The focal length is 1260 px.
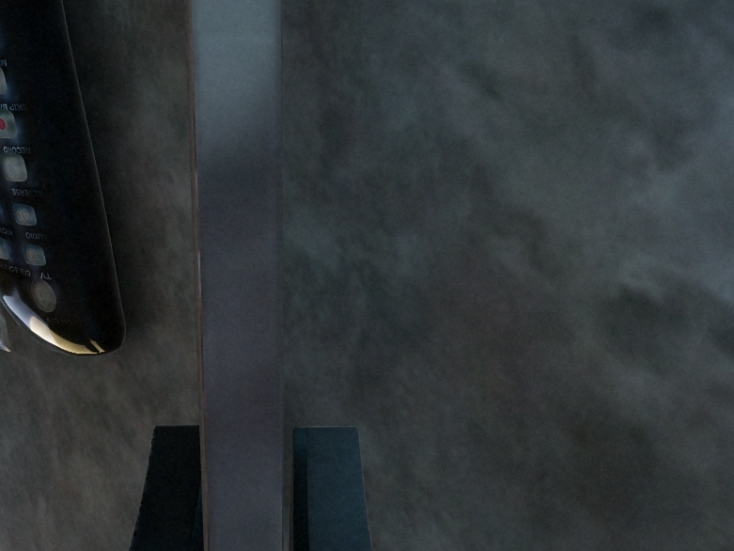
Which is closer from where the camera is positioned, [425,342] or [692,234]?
[692,234]

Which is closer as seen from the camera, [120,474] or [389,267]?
[389,267]

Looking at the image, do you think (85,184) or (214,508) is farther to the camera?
(85,184)

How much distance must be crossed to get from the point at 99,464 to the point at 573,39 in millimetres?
190

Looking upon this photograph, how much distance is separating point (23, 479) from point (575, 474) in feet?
0.670

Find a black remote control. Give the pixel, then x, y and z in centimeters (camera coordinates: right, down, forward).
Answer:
(34,262), at (-7.5, -0.3, 28.0)

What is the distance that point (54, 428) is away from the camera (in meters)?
0.337

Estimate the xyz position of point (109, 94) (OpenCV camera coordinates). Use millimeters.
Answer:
(-57, -40, 276)

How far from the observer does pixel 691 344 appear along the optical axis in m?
0.186

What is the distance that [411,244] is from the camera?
0.725 ft

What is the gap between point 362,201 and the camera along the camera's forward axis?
0.227m

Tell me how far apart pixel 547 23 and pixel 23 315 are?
0.157 m

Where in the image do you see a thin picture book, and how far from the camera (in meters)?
(239, 398), 0.088 meters

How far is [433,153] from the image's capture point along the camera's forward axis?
21.2cm

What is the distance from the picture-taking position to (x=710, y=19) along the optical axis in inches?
6.70

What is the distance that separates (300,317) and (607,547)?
0.248ft

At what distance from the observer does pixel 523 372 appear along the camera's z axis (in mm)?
210

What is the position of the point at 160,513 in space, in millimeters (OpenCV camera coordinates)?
(-18, 21, 111)

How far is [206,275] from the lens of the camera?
8.4cm
